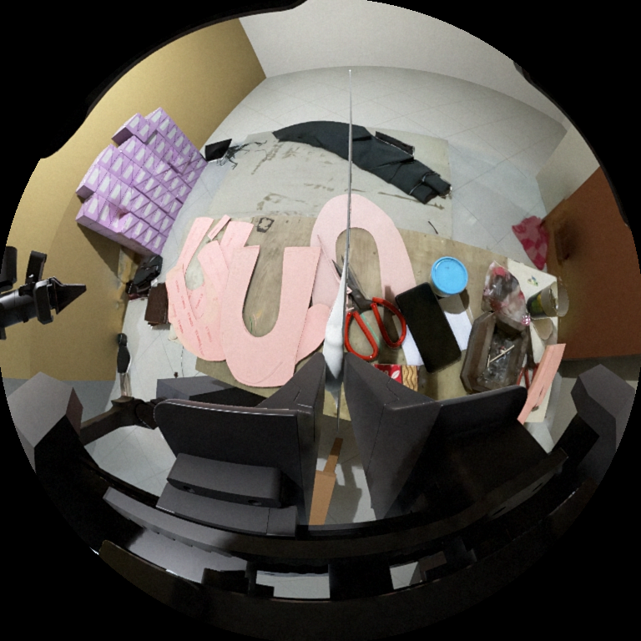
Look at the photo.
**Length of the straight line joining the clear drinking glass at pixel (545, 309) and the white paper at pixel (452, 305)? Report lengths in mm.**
212 mm.

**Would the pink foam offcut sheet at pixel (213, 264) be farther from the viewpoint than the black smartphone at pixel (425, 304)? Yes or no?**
Yes.

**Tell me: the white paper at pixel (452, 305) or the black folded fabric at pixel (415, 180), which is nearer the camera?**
The white paper.

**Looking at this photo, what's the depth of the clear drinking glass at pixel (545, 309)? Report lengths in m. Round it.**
0.28 m.

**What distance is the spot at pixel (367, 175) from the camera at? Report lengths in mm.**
1137 mm.

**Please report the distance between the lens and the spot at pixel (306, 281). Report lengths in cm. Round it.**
44 cm.

